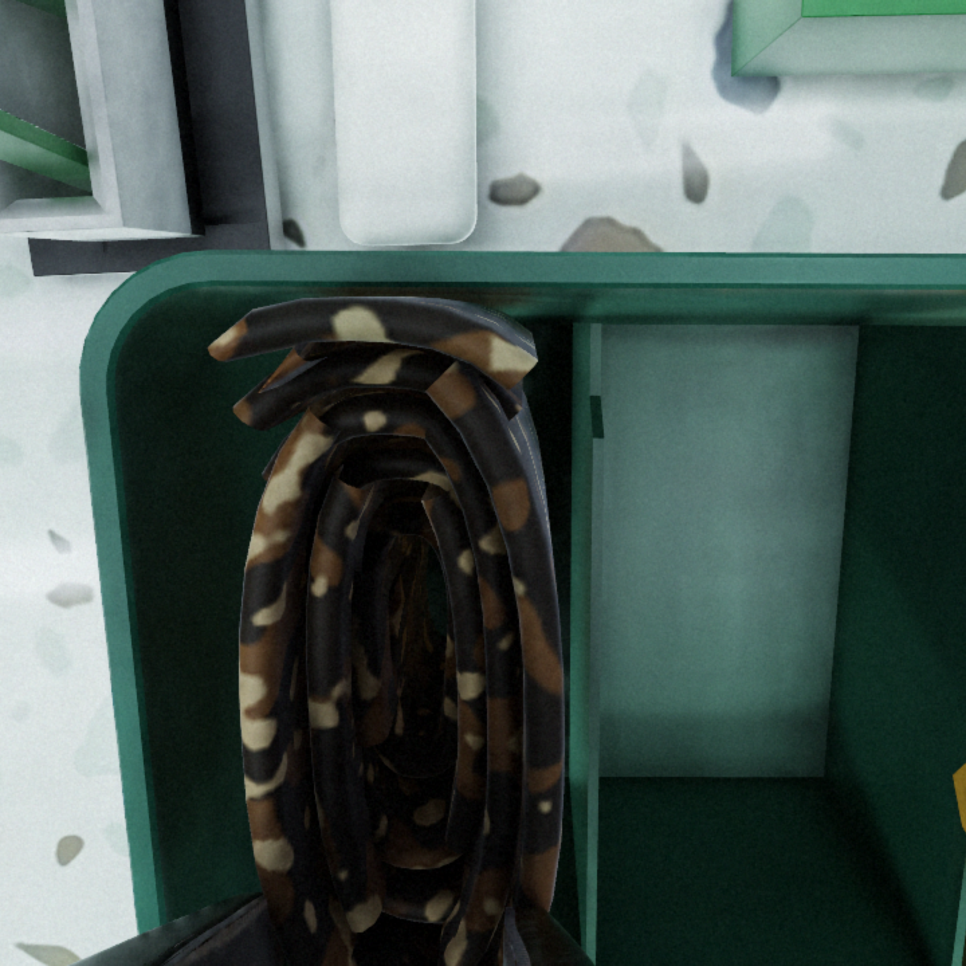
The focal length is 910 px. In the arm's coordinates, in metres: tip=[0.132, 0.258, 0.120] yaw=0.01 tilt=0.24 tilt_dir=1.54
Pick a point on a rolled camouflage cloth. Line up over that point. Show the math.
Rolled camouflage cloth: at (438, 760)
Where the gripper would land: (417, 774)
Gap right in the picture ≈ 0.003 m
Gap up in the picture ≈ 0.002 m
Picture right, in the arm's axes = (cos(yaw), sin(yaw)) = (cos(0.01), sin(0.01)) = (1.000, 0.010)
Picture up, in the arm's axes = (-sin(yaw), cos(yaw)) = (-0.010, 1.000)
Move = gap right * picture right + gap up * picture up = 0.003 * (1.000, 0.010) + 0.002 * (-0.010, 1.000) = (0.003, 0.002) m
Goal = tip + move = (0.132, 0.258) + (0.003, 0.002) = (0.135, 0.260) m
Length of the move = sqrt(0.003^2 + 0.002^2) = 0.004 m
Lined up to begin with (within 0.02 m)? 0.004 < 0.02, so yes
